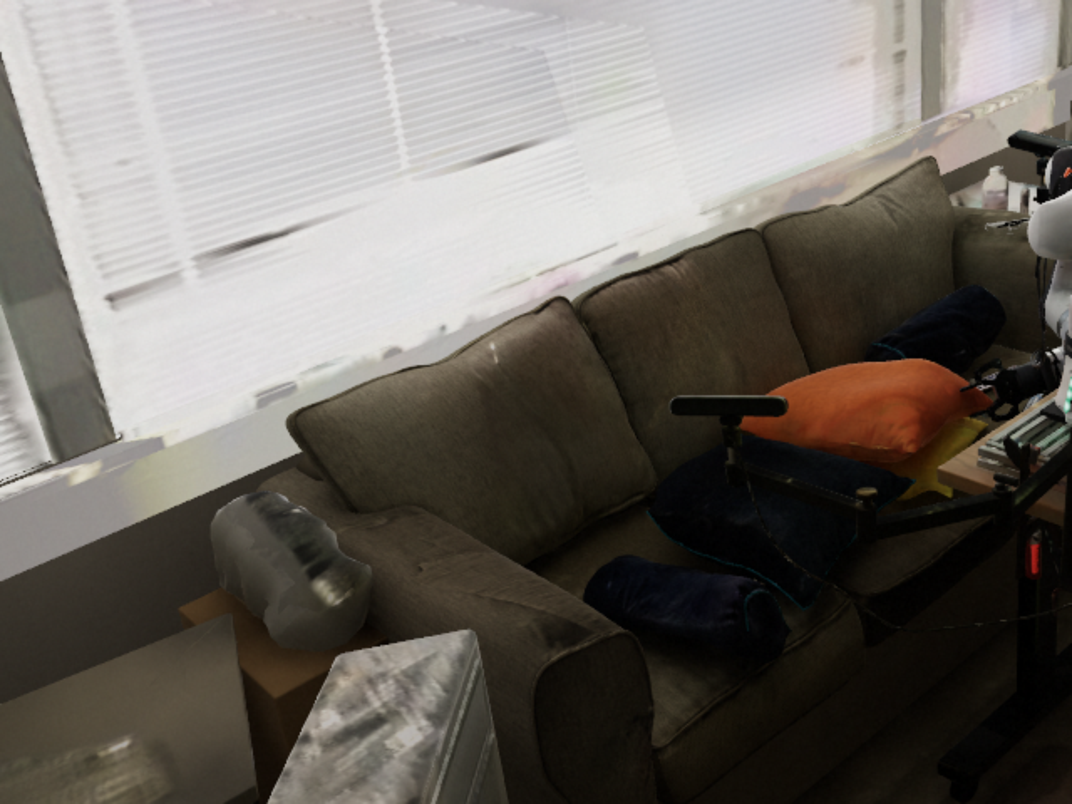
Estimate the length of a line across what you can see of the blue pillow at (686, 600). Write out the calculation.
Actual size ≈ 39.3 cm
Edges: (593, 575), (792, 630)
Size in the image = √((792 − 593)² + (630 − 575)²) = 206 px
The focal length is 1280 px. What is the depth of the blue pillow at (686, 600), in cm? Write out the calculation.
Distance = focal length × actual size ÷ size in the image = 1280 × 39.3 ÷ 206 = 244.2 cm
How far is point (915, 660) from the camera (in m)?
2.729
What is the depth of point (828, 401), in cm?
278.9
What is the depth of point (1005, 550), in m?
2.870
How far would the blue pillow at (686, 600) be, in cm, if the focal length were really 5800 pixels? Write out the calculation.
Distance = focal length × actual size ÷ size in the image = 5800 × 39.3 ÷ 206 = 1106.5 cm
